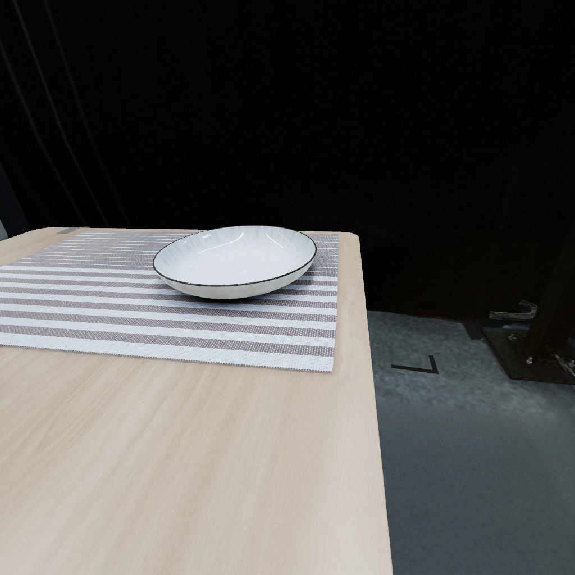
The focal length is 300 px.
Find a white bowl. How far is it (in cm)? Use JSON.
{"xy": [198, 265], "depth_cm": 36.8}
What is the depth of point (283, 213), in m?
1.476
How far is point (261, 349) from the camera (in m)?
0.236
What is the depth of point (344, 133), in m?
1.203
